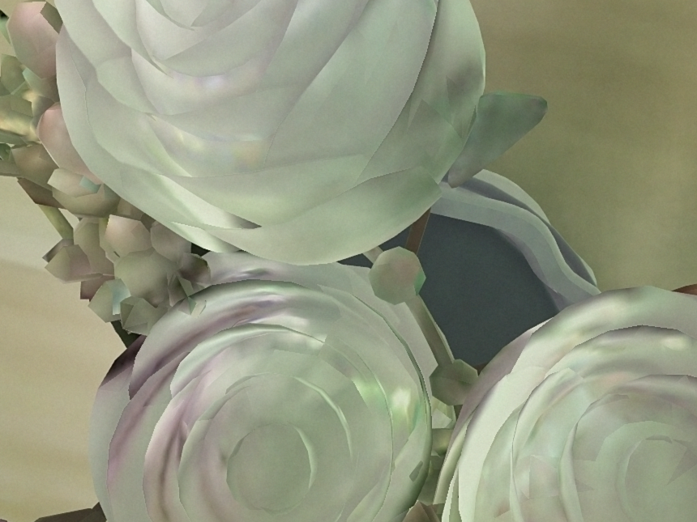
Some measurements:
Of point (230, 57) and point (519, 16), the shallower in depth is point (230, 57).
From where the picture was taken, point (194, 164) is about 6.6 cm away.
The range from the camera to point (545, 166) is 24.5 cm.
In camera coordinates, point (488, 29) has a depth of 23.9 cm.
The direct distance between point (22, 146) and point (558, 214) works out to 19.3 cm.
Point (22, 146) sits 8.3 cm from the camera.
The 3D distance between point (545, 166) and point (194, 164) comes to 19.5 cm.
